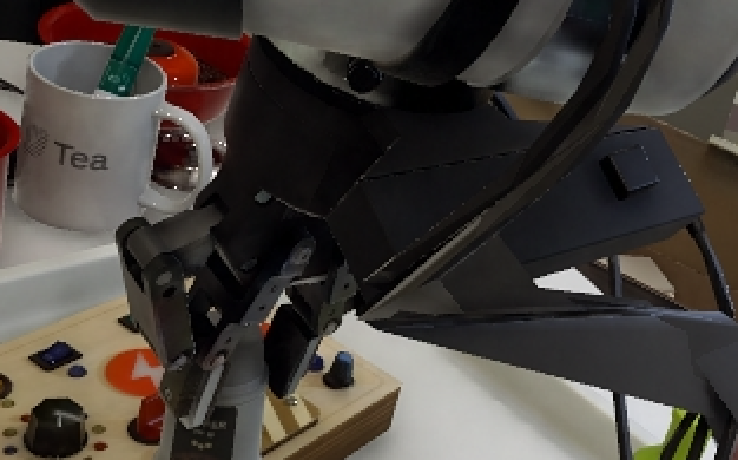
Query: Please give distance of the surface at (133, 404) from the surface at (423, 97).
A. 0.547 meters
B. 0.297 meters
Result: B
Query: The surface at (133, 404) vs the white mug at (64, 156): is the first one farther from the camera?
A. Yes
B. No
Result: B
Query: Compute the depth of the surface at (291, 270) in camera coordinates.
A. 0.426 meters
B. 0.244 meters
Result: A
